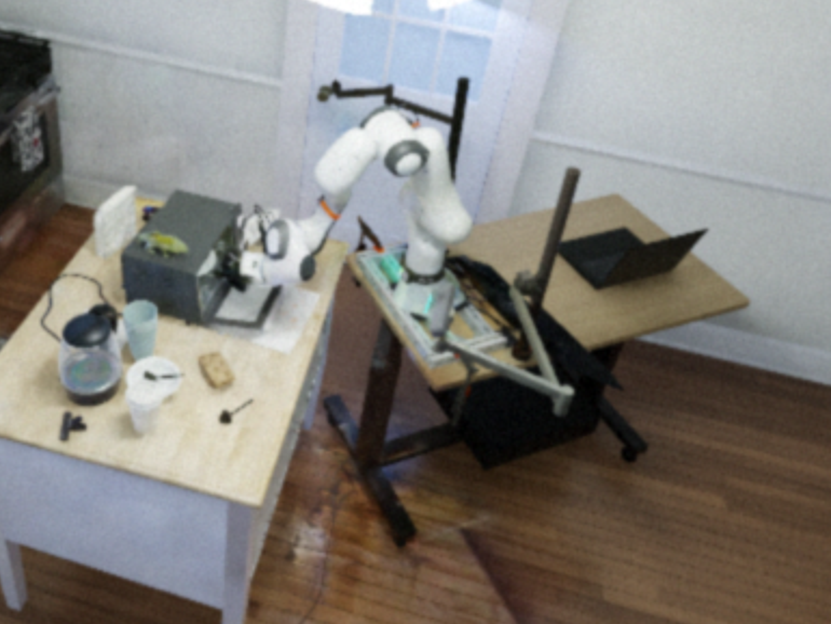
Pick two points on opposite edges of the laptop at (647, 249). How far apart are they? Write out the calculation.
Actual size ≈ 41.1 cm
Edge pixels: (572, 267), (700, 237)
Apparent size = sqrt((700 - 572)^2 + (267 - 237)^2) = 131 px
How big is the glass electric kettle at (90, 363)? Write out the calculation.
Actual size ≈ 23.6 cm
Edge pixels: (90, 308), (90, 403)
Apparent size = 403 - 308 = 95 px
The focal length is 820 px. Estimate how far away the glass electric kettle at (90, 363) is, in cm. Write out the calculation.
Distance from the camera = focal length * actual size / apparent size = 820 * 23.6 / 95 = 203.7 cm
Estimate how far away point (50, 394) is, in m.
2.099
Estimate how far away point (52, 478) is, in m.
2.078
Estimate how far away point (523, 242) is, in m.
2.877
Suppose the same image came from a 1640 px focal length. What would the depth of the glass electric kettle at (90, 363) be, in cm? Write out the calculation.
Distance from the camera = focal length * actual size / apparent size = 1640 * 23.6 / 95 = 407.4 cm
